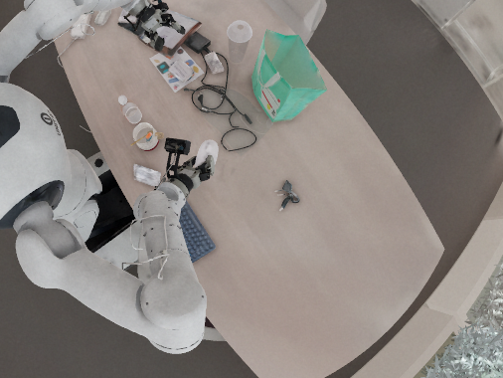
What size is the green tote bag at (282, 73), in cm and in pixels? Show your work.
Actual size ≈ 27.5 cm
Endpoints: (261, 42), (305, 108)
Size in the image = √((305 − 261)² + (108 − 42)²) = 79 px
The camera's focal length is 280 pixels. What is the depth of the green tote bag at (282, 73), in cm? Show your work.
Depth = focal length × actual size / size in the image = 280 × 27.5 / 79 = 97.5 cm
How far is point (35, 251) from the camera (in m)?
0.377
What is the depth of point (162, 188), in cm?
70.4
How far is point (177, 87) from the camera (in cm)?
107.1
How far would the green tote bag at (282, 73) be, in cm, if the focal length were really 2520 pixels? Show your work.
Depth = focal length × actual size / size in the image = 2520 × 27.5 / 79 = 877.2 cm
